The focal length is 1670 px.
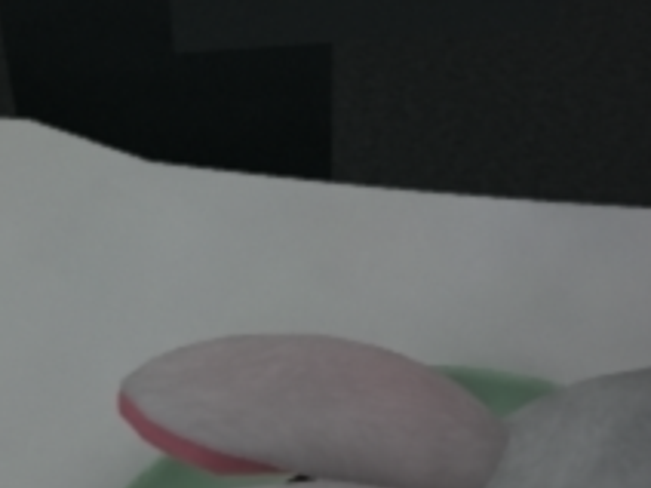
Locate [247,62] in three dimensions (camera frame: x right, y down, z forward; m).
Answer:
(-0.034, -0.077, 0.723)

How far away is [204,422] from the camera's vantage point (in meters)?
0.22

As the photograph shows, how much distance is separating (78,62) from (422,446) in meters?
0.52

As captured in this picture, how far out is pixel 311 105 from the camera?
2.433 feet

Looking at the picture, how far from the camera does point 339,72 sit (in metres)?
1.78

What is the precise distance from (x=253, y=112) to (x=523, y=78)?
1062mm

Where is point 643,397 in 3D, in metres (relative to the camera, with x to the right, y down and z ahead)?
(0.043, 0.021, 0.236)

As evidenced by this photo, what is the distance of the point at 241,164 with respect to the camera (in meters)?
0.77

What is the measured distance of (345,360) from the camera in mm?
231

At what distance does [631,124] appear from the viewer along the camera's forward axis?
1.72 metres

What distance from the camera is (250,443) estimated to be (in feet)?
0.72

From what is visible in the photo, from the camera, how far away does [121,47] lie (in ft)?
2.35

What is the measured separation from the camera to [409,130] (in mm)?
1720

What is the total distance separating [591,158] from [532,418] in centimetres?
146.9

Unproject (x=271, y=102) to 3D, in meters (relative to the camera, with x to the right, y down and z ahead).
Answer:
(-0.024, -0.062, 0.740)

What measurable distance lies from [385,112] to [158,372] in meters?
1.52

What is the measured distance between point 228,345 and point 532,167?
146.8cm
